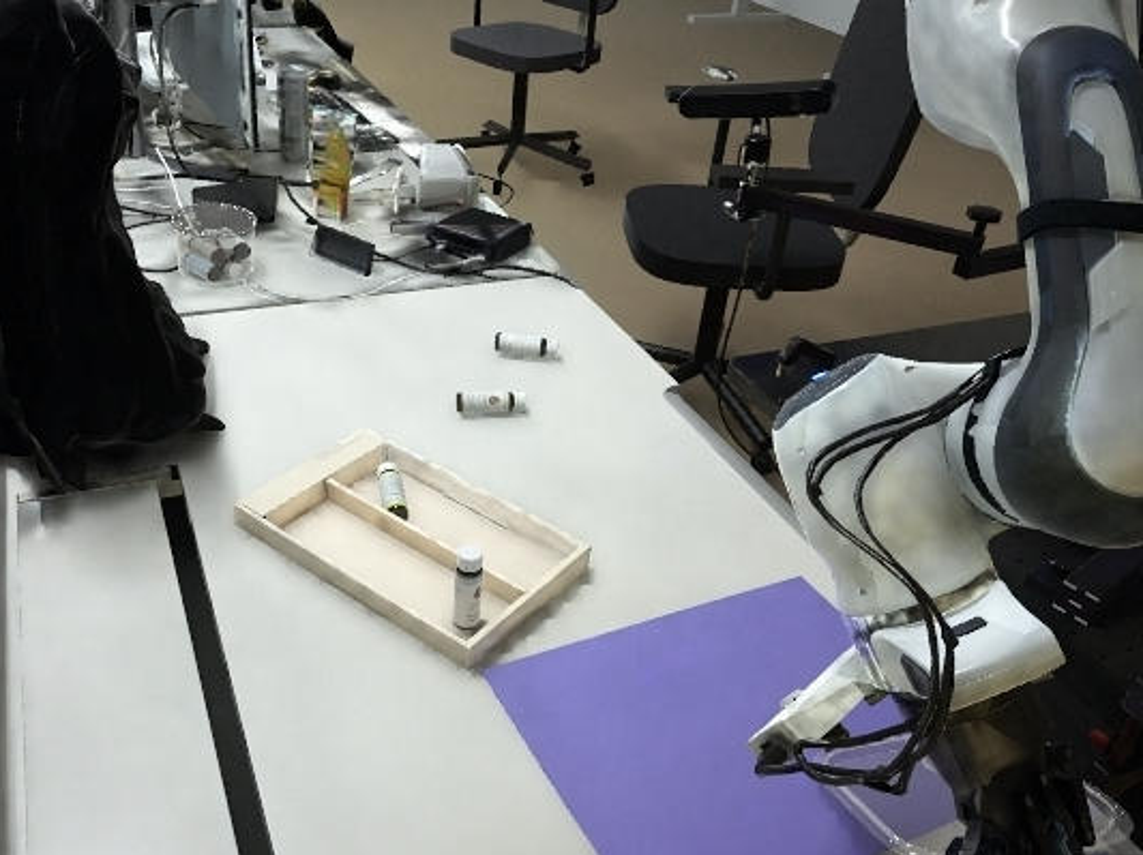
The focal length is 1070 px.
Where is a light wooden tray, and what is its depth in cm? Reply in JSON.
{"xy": [331, 517], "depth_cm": 103.9}
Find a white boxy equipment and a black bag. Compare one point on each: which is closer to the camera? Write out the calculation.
White boxy equipment: pixel (451, 187), depth ≈ 169.7 cm
Black bag: pixel (26, 187), depth ≈ 89.3 cm
Comparison: 89.3 < 169.7
Answer: black bag
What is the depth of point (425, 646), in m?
0.899
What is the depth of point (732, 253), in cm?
226.5
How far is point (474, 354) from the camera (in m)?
1.335
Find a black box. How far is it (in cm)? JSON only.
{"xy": [464, 226], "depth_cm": 159.1}
